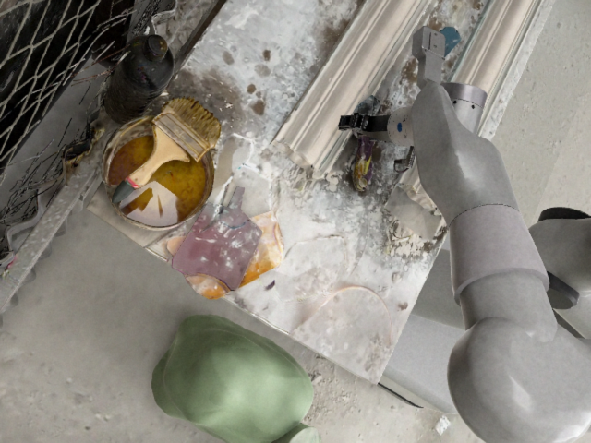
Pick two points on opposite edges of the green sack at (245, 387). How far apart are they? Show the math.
Actual span ≈ 24.0 cm
Endpoints: (220, 440), (269, 338)
Span in pixels = √((269 - 220)² + (440 - 338)²) = 113 px
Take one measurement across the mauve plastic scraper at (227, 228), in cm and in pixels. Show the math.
Actual span ≈ 13.6 cm
Endpoints: (205, 273), (242, 198)
Span in pixels = √((242 - 205)² + (273 - 198)²) = 84 px
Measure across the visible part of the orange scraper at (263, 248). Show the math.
Actual span ≈ 10.7 cm
Endpoints: (260, 275), (269, 210)
Span in pixels = √((269 - 260)² + (275 - 210)²) = 66 px
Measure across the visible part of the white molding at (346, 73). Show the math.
Actual span ≈ 11.3 cm
Endpoints: (325, 60), (376, 93)
Span in pixels = √((376 - 325)² + (93 - 60)²) = 61 px
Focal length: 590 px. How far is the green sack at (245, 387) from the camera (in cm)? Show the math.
Distance from the camera = focal length × actual span / span in pixels = 590 × 24.0 / 113 = 125.3 cm
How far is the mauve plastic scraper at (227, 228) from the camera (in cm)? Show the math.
Distance from the camera = focal length × actual span / span in pixels = 590 × 13.6 / 84 = 95.5 cm
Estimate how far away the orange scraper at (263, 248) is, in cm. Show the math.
Distance from the camera = focal length × actual span / span in pixels = 590 × 10.7 / 66 = 95.7 cm
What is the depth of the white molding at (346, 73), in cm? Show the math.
Distance from the camera = focal length × actual span / span in pixels = 590 × 11.3 / 61 = 109.3 cm
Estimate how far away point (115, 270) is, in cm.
157.9
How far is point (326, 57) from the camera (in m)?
1.06
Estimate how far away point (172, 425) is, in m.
1.57
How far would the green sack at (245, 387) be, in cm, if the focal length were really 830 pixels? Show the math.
Distance from the camera = focal length × actual span / span in pixels = 830 × 24.0 / 113 = 176.3 cm
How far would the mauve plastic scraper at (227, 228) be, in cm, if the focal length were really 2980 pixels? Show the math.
Distance from the camera = focal length × actual span / span in pixels = 2980 × 13.6 / 84 = 482.5 cm
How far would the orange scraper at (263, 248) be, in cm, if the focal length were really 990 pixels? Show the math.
Distance from the camera = focal length × actual span / span in pixels = 990 × 10.7 / 66 = 160.5 cm
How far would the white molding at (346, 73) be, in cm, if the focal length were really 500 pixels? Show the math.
Distance from the camera = focal length × actual span / span in pixels = 500 × 11.3 / 61 = 92.6 cm
